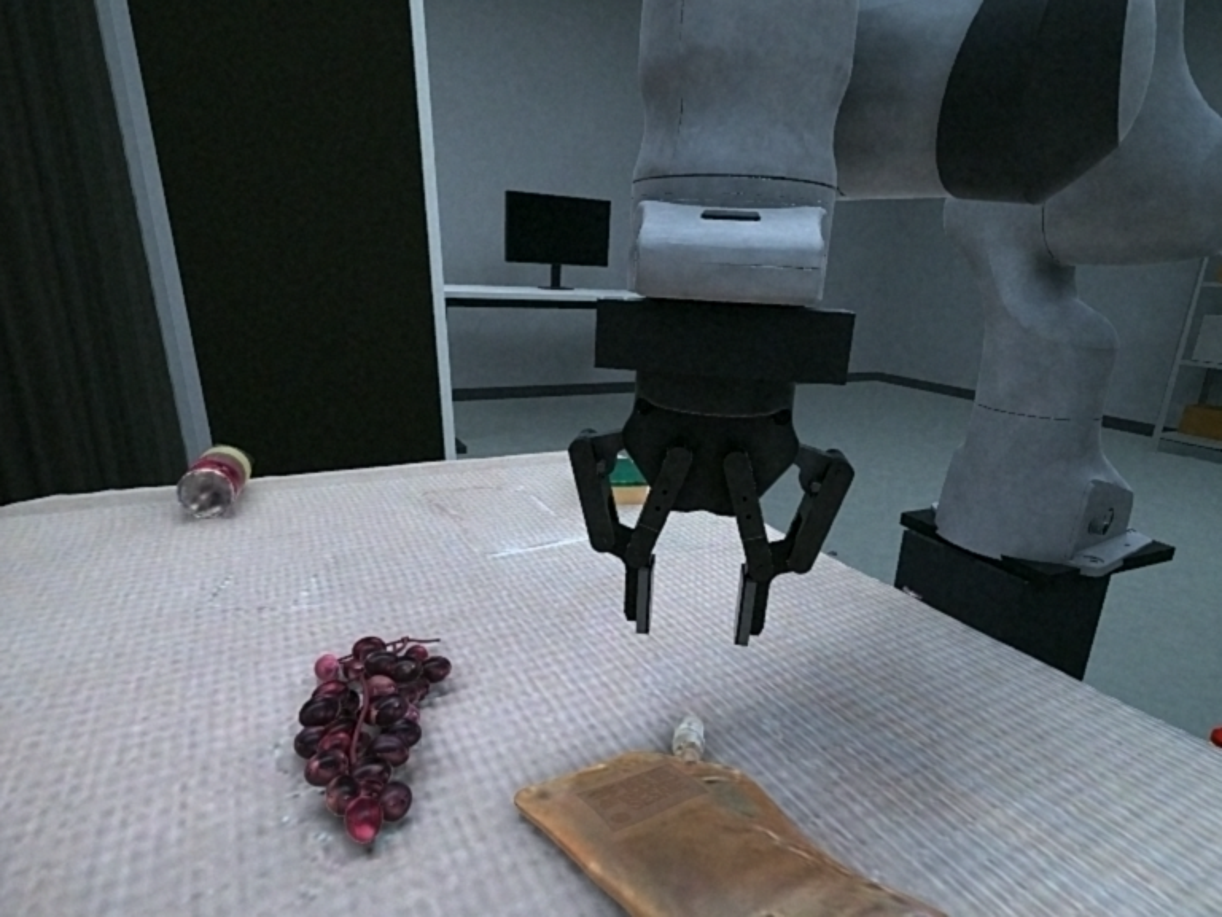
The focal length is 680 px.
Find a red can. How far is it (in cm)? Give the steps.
Position in the image: (196, 492)
Opposite edges: (196, 461), (235, 500)
Apparent span = sqrt((235 - 196)^2 + (500 - 461)^2) = 55 px
Physical span ≈ 5.7 cm
Distance from the camera = focal length * physical span / apparent span = 680 * 5.7 / 55 = 70.5 cm
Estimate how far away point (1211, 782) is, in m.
0.382
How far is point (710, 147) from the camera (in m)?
0.259
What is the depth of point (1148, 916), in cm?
29.8
